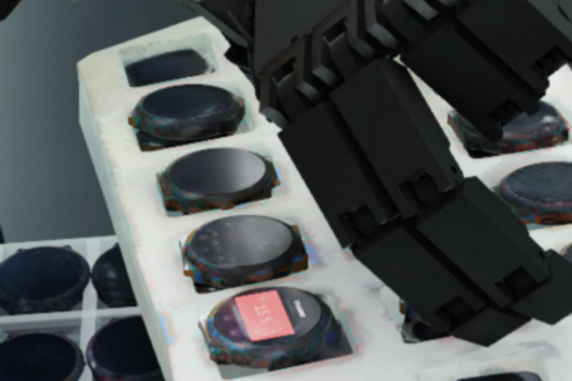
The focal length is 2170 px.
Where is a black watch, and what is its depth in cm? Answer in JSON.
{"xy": [196, 175], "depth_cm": 104.9}
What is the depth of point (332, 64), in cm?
85.3
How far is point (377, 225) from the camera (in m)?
0.85
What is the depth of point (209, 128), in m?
1.10
